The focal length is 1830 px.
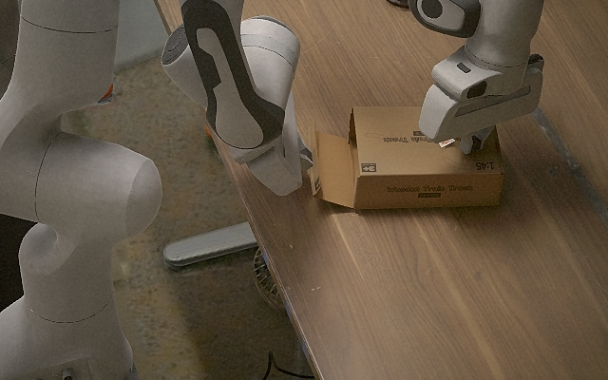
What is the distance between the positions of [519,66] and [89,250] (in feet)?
2.185

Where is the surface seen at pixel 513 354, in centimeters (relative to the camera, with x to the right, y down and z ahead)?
(27.4, 21.6, 239.4)

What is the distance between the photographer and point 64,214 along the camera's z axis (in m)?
2.082

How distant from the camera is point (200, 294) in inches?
143.10

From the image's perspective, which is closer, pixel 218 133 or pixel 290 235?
pixel 218 133

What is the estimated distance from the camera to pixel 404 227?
8.391 ft

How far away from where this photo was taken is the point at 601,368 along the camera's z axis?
7.806 ft

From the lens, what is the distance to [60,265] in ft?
7.047

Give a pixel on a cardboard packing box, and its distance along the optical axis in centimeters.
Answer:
(389,162), 254.5 centimeters

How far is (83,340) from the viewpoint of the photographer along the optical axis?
225.3 centimetres

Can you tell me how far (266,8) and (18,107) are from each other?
90.3 centimetres

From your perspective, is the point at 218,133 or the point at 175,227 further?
the point at 175,227

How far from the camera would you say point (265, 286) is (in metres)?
3.558

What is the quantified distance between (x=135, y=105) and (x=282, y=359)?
0.795 m

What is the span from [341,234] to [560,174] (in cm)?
33.9

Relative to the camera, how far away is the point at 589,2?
2.913 m

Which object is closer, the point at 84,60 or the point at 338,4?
the point at 84,60

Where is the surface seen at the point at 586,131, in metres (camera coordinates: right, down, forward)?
(0.417, -0.086, 2.699)
